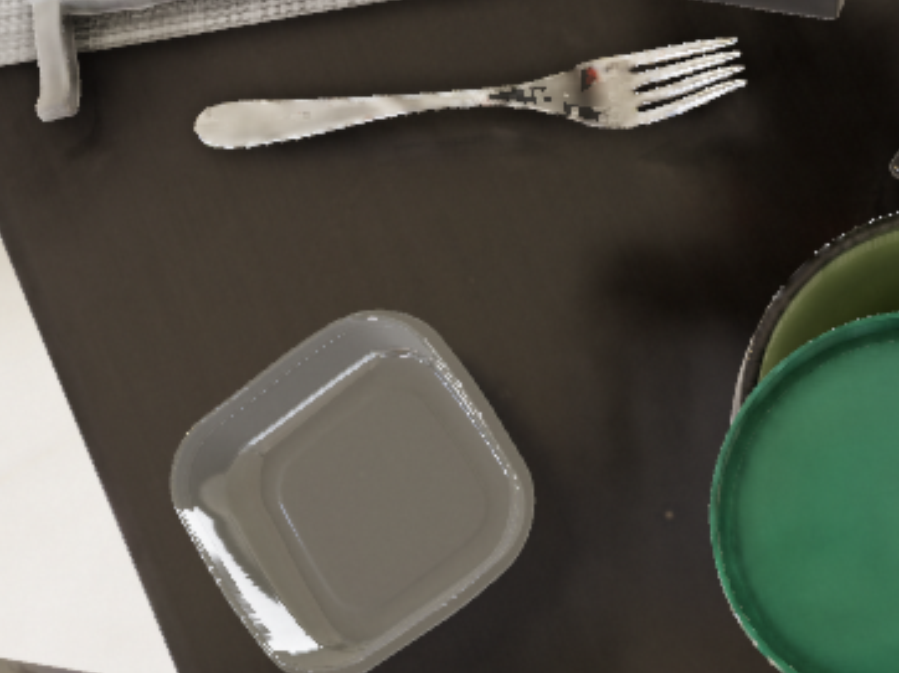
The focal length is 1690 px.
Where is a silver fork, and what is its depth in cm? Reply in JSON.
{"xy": [594, 103], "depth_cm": 50.8}
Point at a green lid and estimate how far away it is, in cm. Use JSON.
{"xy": [843, 540], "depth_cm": 36.0}
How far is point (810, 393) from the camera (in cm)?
36.7
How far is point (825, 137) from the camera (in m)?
0.493
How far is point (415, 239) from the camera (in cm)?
51.6
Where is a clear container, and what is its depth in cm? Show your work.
Pixel: (363, 522)
Edges: (218, 583), (489, 403)
Span in the image = sqrt((489 - 218)^2 + (583 - 403)^2) = 325 px
True span: about 9.1 cm
Depth = focal length * true span / span in the image = 1690 * 9.1 / 325 = 47.3 cm
